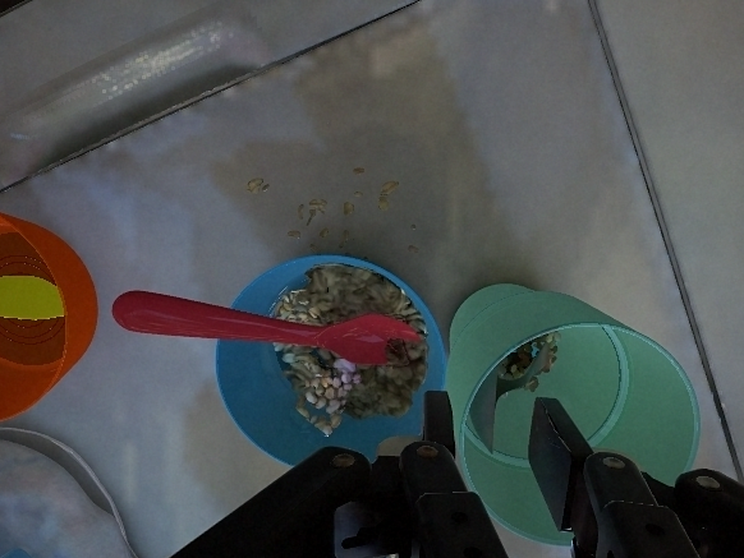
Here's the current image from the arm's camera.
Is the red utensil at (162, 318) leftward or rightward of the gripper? Left
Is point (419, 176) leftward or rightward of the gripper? Left
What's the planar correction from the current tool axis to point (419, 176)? Left by 1.8 cm, then up by 7.4 cm
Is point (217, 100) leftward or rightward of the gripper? Left
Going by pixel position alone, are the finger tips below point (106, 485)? No
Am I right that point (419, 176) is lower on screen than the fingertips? No
